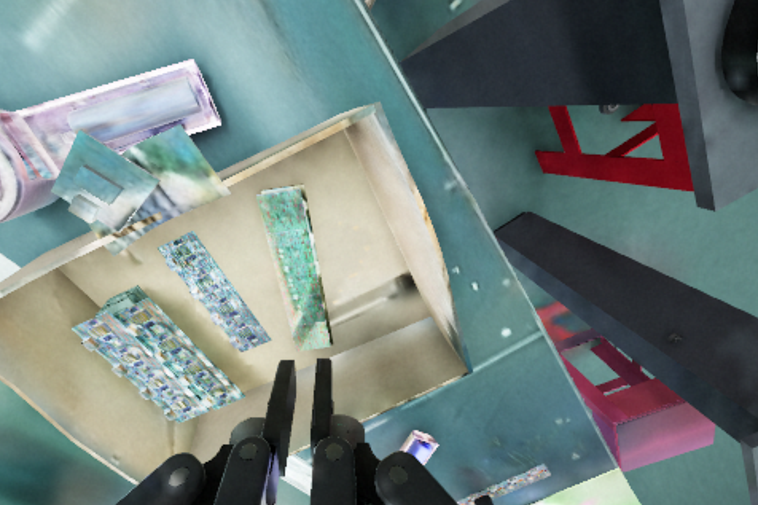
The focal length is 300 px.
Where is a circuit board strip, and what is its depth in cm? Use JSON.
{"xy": [308, 319], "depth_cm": 25.4}
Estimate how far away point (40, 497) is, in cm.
36.1
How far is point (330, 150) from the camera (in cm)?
20.0
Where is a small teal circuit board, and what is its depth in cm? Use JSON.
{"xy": [126, 191], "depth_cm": 11.7}
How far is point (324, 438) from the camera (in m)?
0.095
